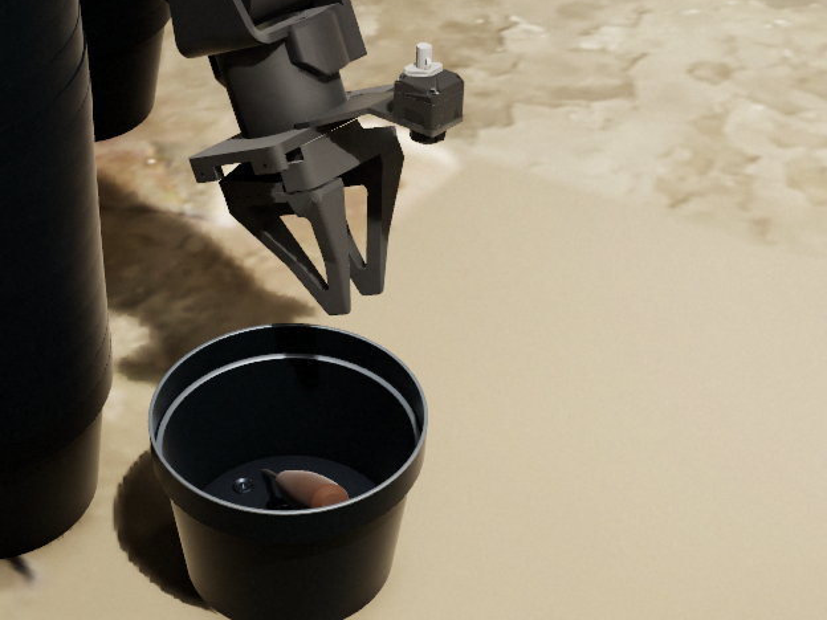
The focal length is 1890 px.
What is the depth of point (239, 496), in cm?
103.8
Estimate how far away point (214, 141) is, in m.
1.35
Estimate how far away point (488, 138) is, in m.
1.37
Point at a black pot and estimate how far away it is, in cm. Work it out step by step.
Position in the image: (252, 559)
Edge pixels: (155, 471), (420, 471)
Size in the image = 420 - 155 = 265 px
Actual size ≈ 13.2 cm
Depth = focal length · actual size / size in the image = 1890 · 13.2 / 265 = 94.1 cm
